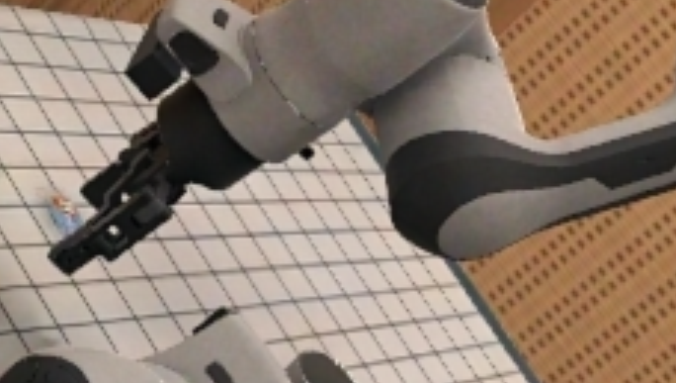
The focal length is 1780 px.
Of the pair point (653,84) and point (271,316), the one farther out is point (653,84).
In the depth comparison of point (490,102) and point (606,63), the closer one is point (490,102).
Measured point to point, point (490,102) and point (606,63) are 1.30 m apart.
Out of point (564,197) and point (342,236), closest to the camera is point (564,197).
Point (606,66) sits 2.41 m from the camera.
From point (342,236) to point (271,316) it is 0.23 m.
